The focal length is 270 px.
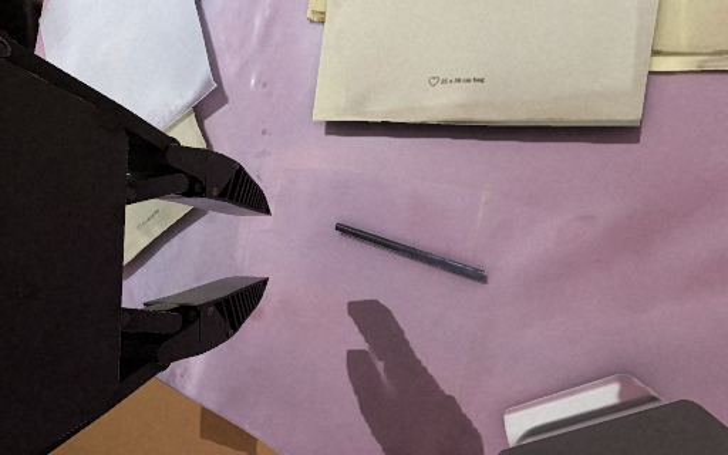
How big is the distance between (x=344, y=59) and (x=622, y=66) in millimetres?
216

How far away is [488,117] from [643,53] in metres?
0.102

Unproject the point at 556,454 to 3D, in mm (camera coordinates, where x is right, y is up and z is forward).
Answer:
(113, -133, 159)

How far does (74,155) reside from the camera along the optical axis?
0.202ft

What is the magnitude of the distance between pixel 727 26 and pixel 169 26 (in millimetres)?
532

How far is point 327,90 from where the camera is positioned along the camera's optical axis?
26.5 centimetres

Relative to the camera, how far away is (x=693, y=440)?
0.134m

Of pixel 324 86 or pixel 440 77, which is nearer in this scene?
pixel 440 77

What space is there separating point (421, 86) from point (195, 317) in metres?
0.235

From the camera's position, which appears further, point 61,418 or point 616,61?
point 616,61

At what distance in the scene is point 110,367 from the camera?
6.9 centimetres

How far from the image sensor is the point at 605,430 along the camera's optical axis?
0.514ft

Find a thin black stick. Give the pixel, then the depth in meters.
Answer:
(361, 235), 0.257 meters

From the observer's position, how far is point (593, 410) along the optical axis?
0.179 m

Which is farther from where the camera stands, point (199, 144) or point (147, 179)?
point (199, 144)

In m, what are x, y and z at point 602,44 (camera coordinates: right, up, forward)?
(0.170, 0.130, 0.193)

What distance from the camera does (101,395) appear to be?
67 millimetres

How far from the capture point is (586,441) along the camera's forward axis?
157 millimetres
